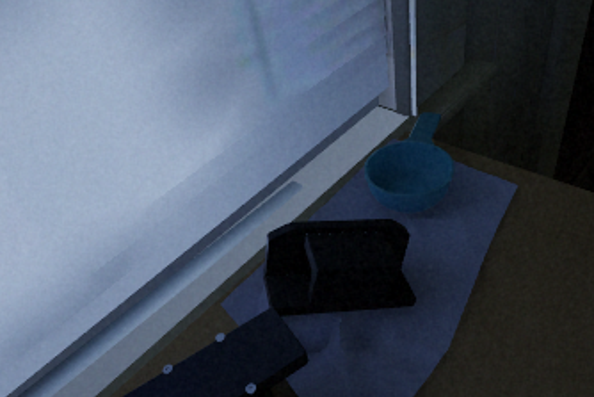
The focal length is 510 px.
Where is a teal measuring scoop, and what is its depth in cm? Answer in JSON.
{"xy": [415, 187], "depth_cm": 43.7}
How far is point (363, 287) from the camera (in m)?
0.33
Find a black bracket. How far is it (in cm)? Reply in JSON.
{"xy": [354, 282], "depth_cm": 32.2}
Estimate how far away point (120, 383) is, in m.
0.37
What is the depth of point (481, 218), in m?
0.40
